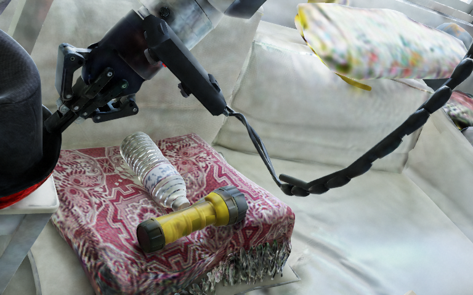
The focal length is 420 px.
Query: What's the grasp width for the clear plastic bottle at [158, 186]? Roughly is fine. Say it as you would aloud.
Result: three inches
Query: How far does the camera sit from the clear plastic bottle at [158, 186]? Roughly is fine. Say it as you would aloud.
Result: thirty inches
